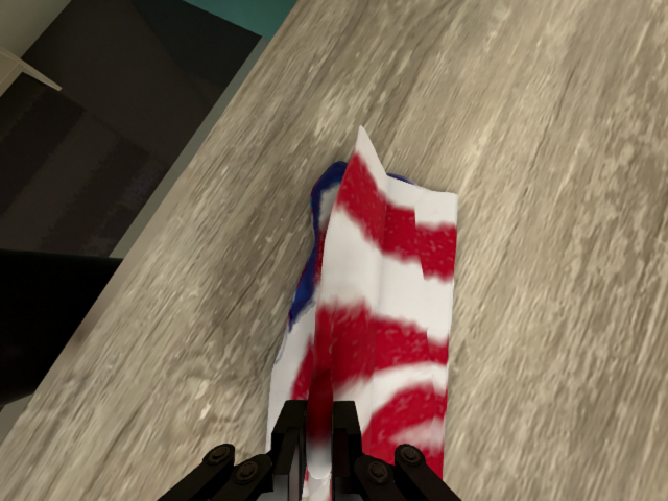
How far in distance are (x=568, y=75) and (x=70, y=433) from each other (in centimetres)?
47.6

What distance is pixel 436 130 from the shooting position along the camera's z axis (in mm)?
162

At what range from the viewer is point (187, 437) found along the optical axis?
0.13 meters

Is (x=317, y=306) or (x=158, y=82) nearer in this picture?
(x=317, y=306)

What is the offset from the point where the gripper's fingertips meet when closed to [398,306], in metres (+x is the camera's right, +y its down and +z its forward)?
(0.048, -0.028, 0.051)

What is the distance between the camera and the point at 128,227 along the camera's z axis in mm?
1025

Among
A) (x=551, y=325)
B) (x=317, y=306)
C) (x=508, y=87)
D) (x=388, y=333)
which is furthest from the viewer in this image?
(x=508, y=87)

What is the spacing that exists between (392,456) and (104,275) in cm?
30.0

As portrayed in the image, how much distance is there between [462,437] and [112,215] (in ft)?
5.22

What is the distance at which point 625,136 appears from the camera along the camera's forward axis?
0.16 m

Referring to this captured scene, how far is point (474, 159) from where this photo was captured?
0.523 ft

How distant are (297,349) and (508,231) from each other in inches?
7.19

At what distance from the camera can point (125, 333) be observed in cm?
13.8

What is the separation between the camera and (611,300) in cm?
14.6

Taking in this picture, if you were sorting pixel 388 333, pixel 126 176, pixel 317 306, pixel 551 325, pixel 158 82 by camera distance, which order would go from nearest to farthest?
1. pixel 317 306
2. pixel 388 333
3. pixel 551 325
4. pixel 126 176
5. pixel 158 82

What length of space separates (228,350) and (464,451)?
6.99 inches

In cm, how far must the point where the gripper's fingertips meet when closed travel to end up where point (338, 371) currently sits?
1.8

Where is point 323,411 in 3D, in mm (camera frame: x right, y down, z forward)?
(-4, 55, 65)

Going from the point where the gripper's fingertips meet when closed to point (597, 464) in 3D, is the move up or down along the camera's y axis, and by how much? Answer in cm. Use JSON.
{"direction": "down", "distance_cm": 8.1}

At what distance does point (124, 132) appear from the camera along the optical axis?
3.607 feet

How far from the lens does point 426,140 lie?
6.34 inches

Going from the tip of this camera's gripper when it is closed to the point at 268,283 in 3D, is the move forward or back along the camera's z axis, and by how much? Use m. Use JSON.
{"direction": "forward", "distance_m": 0.066}

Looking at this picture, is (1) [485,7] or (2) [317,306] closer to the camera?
(2) [317,306]

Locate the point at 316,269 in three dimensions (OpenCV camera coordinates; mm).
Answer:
(-12, 14, 137)

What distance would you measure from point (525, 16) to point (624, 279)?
0.24 m

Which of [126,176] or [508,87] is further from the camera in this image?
[126,176]

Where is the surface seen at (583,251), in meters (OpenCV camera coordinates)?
(0.195, 0.000, 0.151)
